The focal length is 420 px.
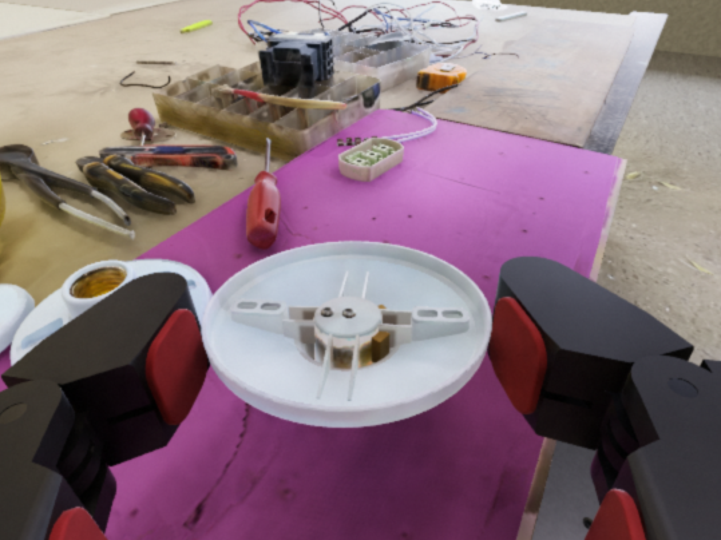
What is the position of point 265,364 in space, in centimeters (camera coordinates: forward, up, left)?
(15.7, -3.5, 3.6)

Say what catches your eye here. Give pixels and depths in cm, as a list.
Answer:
- utility knife (166, 158): 46.0 cm
- pale electrical fitting (360, 163): 40.5 cm
- white lamp holder (418, 310): 17.4 cm
- dark blue contactor (289, 66): 51.5 cm

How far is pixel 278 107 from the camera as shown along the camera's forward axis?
1.689ft

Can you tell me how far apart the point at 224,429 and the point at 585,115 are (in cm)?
56.2

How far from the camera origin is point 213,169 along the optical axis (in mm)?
465

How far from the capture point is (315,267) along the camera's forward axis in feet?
0.707

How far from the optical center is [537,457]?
0.676 feet

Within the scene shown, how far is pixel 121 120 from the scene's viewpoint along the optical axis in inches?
22.49

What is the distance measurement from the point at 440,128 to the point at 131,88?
0.528 metres

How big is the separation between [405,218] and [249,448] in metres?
0.221

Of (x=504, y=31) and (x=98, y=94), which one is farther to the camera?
(x=504, y=31)

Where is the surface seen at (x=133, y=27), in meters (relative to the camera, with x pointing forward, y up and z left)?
(1.050, 0.637, 0.596)

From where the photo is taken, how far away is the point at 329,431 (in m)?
0.215

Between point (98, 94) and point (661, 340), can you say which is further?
point (98, 94)

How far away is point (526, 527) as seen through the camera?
0.606 ft

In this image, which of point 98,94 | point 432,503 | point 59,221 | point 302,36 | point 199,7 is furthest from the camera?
point 199,7

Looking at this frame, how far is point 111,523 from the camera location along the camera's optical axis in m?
0.182

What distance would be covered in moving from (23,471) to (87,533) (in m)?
0.019
